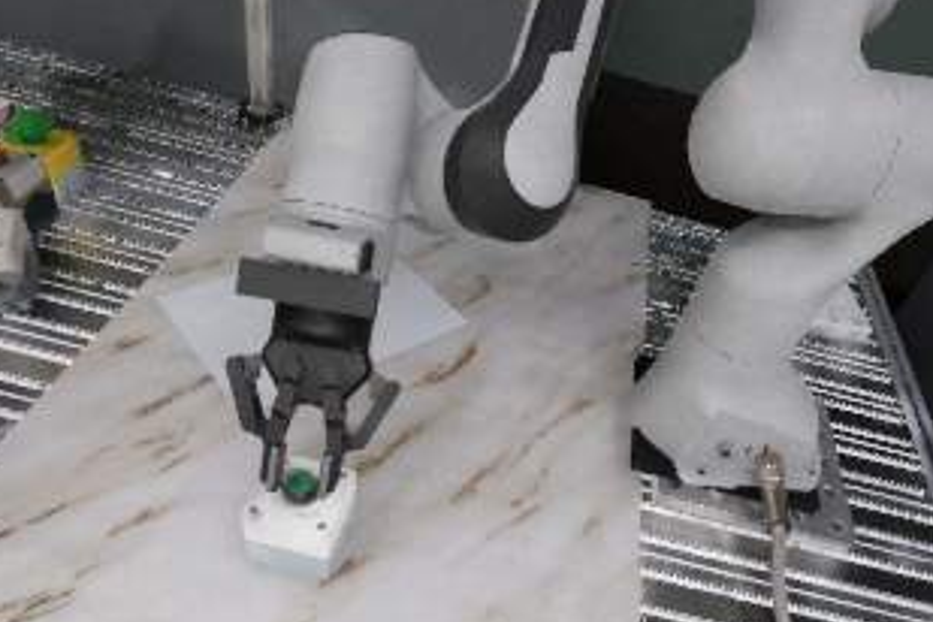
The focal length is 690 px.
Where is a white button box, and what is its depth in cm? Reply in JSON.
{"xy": [279, 529], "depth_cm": 54.1}
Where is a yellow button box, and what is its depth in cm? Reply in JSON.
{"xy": [49, 143], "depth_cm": 83.7}
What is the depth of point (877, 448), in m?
0.866
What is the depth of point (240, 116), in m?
1.081
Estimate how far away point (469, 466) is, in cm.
71.6
